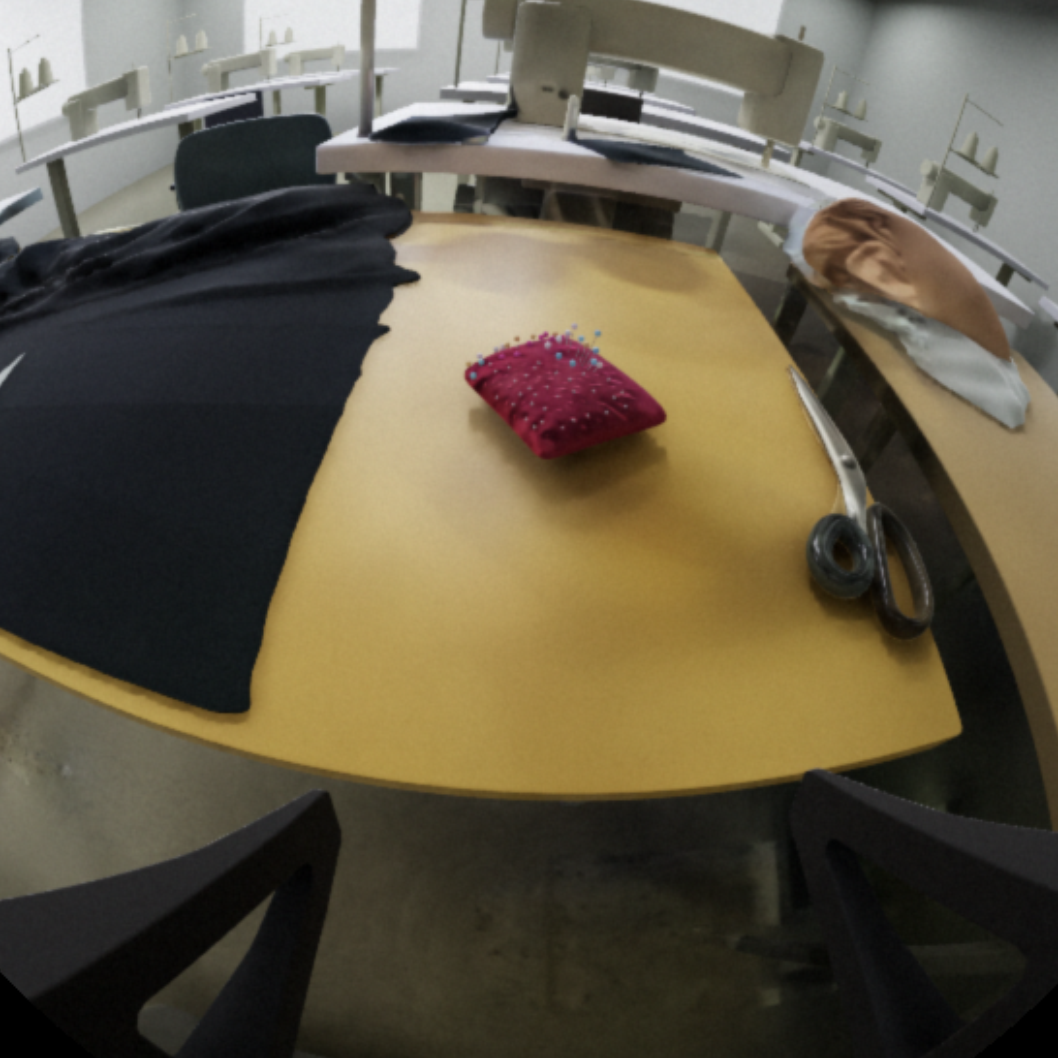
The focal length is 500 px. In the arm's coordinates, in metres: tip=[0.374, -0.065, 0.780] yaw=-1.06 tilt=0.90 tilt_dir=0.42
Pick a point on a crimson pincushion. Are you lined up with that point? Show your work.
Crimson pincushion: at (549, 402)
Where the gripper would land, going straight down: (480, 848)
Offset right in the picture ≈ 0.008 m
Offset up in the picture ≈ 0.198 m
Picture right, in the arm's axes = (cos(yaw), sin(yaw)) = (cos(-1.06), sin(-1.06)) = (0.489, -0.872)
Picture up, in the arm's axes = (-sin(yaw), cos(yaw)) = (0.872, 0.489)
Move = offset right * picture right + offset up * picture up = 0.008 * (0.489, -0.872) + 0.198 * (0.872, 0.489) = (0.177, 0.090) m
New position = tip + move = (0.374, -0.065) + (0.177, 0.090) = (0.551, 0.025) m
Length of the move = sqrt(0.177^2 + 0.090^2) = 0.199 m
Lined up (within 0.02 m)? 0.199 >= 0.02, so no
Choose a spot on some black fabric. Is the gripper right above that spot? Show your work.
Black fabric: at (121, 436)
Where the gripper would land, going straight down: (480, 848)
Offset right in the picture ≈ -0.258 m
Offset up in the picture ≈ 0.177 m
Picture right, in the arm's axes = (cos(yaw), sin(yaw)) = (cos(-1.06), sin(-1.06)) = (0.489, -0.872)
Picture up, in the arm's axes = (-sin(yaw), cos(yaw)) = (0.872, 0.489)
Move = offset right * picture right + offset up * picture up = -0.258 * (0.489, -0.872) + 0.177 * (0.872, 0.489) = (0.028, 0.312) m
New position = tip + move = (0.374, -0.065) + (0.028, 0.312) = (0.402, 0.247) m
Length of the move = sqrt(0.028^2 + 0.312^2) = 0.313 m
Lined up (within 0.02 m)? 0.313 >= 0.02, so no
